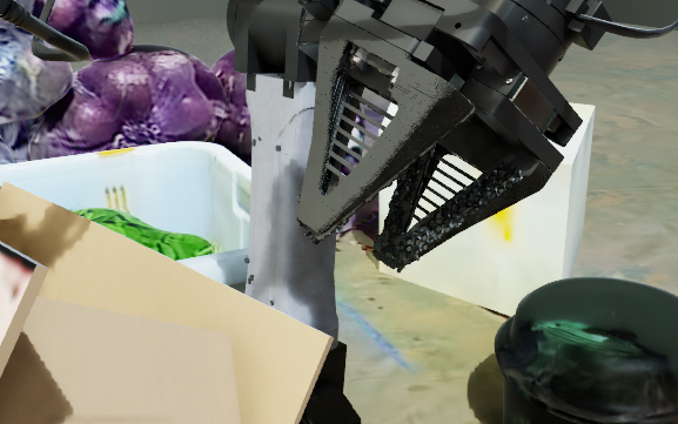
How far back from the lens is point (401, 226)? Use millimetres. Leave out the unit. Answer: 342
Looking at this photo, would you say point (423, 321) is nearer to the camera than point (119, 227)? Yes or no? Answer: No.
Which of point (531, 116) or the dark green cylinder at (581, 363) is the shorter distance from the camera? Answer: point (531, 116)
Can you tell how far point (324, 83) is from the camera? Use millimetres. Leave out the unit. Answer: 290
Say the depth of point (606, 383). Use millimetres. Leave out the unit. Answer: 861
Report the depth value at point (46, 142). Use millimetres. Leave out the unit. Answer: 1197
